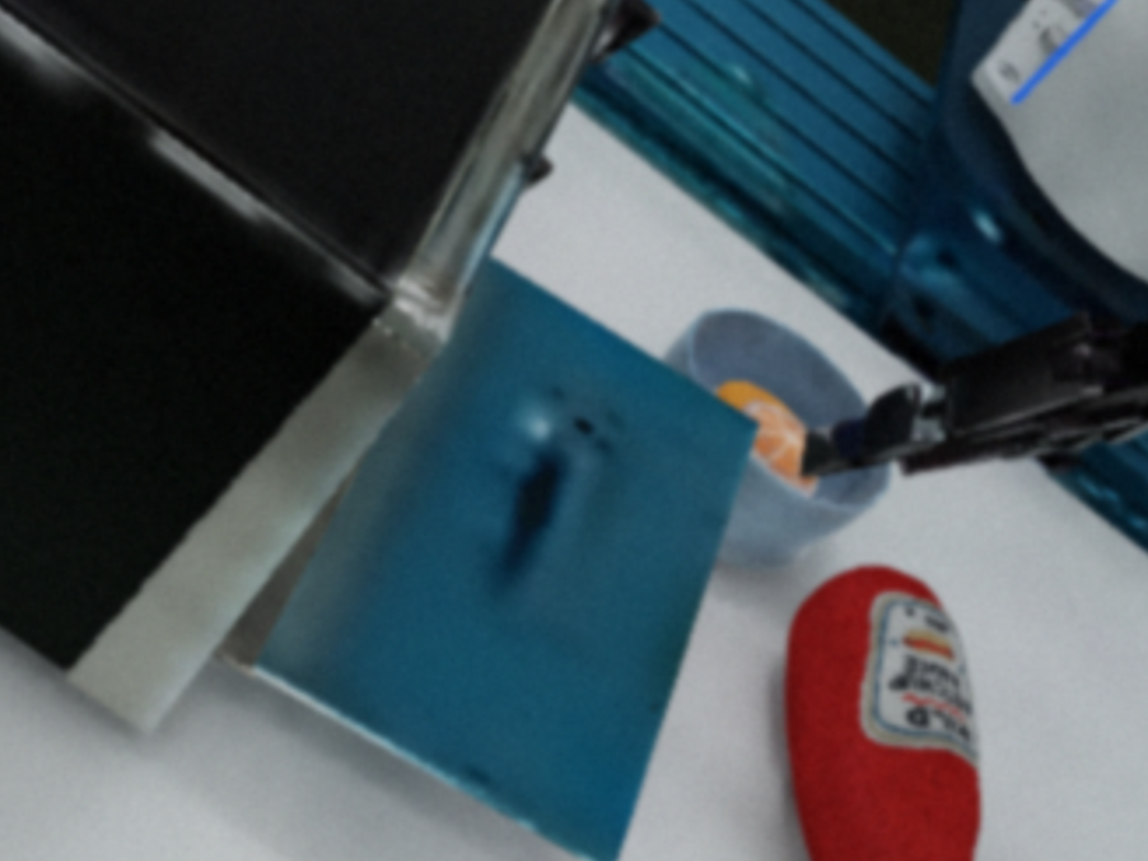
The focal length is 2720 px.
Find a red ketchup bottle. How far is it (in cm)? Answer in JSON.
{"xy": [873, 645], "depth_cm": 110.2}
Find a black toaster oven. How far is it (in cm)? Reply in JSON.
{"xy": [211, 260], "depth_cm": 78.0}
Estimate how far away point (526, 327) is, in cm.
110.0
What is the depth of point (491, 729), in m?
0.93
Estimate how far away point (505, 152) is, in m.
0.86
